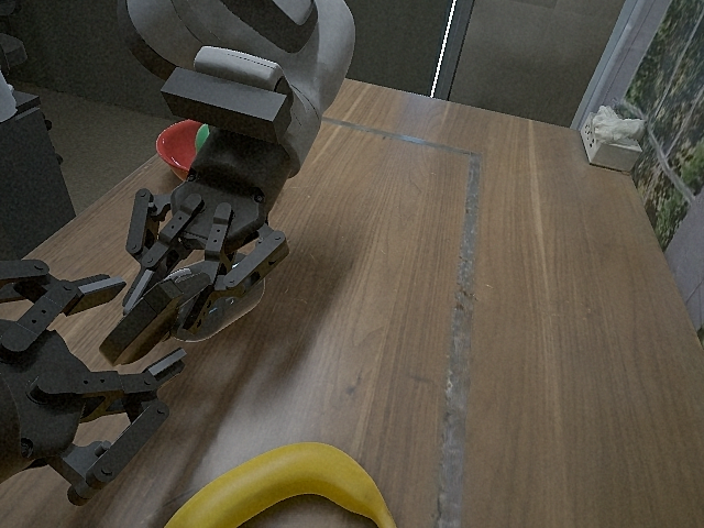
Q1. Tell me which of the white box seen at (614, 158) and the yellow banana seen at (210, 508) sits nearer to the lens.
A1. yellow banana

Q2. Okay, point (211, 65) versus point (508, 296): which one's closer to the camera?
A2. point (211, 65)

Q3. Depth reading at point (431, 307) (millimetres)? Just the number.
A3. 512

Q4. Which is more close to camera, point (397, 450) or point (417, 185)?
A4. point (397, 450)

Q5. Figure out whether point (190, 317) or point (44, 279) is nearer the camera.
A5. point (44, 279)

